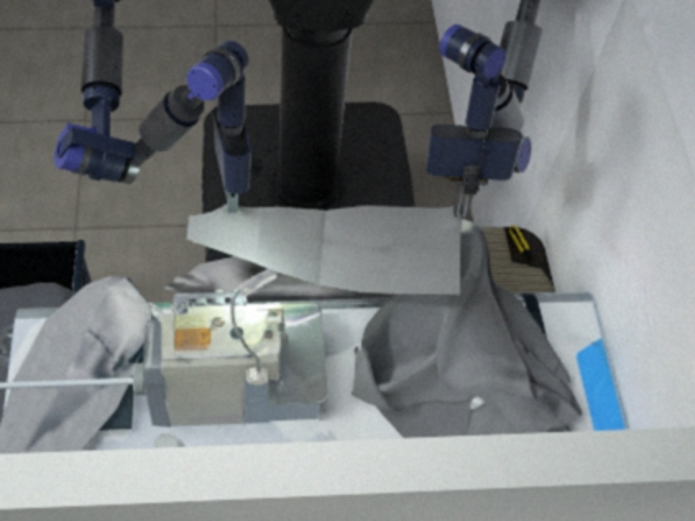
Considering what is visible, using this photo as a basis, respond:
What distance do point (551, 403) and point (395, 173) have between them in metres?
0.962

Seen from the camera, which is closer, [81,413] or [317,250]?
[81,413]

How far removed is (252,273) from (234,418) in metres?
0.465

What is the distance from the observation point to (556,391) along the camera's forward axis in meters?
1.826

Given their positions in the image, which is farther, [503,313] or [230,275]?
[230,275]

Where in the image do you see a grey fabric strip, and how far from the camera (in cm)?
[418,265], 179.4 cm

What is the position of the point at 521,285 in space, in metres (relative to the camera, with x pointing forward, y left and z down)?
(2.176, -0.407, 0.058)

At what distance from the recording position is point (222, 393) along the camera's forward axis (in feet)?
5.355

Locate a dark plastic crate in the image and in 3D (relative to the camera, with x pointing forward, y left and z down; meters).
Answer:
(33, 262), at (2.219, 0.773, 0.004)

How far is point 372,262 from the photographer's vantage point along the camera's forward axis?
1799 mm

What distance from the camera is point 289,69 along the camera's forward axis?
2.090 m

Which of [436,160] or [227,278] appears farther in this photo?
[227,278]

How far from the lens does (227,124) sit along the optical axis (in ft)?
5.167

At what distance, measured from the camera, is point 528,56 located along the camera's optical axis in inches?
73.75

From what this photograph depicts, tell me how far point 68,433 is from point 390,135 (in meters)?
1.344

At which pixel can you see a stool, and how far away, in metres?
[536, 253], 2.241 metres

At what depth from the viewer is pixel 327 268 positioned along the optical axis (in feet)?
5.883

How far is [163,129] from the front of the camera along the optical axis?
1.579 m

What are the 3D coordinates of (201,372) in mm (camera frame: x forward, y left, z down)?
(1577, 254, 194)

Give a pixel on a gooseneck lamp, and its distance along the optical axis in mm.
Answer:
(257, 372), 1559 mm

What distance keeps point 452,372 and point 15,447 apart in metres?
0.851
